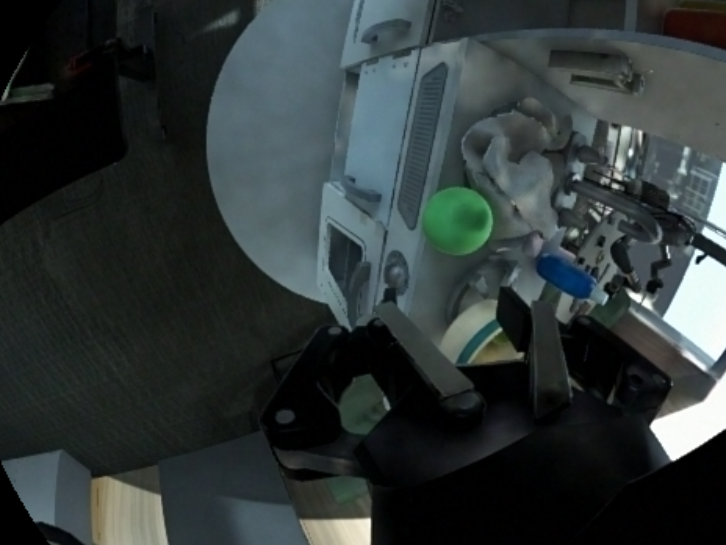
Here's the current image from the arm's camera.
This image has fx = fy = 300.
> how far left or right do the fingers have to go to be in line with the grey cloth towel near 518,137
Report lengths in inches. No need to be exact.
right 5
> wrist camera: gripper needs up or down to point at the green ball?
up
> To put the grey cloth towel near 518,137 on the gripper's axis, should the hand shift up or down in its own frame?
up
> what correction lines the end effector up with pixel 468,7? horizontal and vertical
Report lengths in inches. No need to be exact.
right 3 and up 12
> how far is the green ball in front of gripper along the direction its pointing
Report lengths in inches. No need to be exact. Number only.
4
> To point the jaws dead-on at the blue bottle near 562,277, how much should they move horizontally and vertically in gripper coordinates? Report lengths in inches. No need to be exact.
right 9 and down 3
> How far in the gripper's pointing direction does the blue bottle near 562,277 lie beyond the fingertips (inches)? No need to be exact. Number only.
9
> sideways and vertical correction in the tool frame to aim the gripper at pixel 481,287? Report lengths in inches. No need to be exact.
right 3 and down 3
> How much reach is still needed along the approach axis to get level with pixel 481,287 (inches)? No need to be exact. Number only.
7
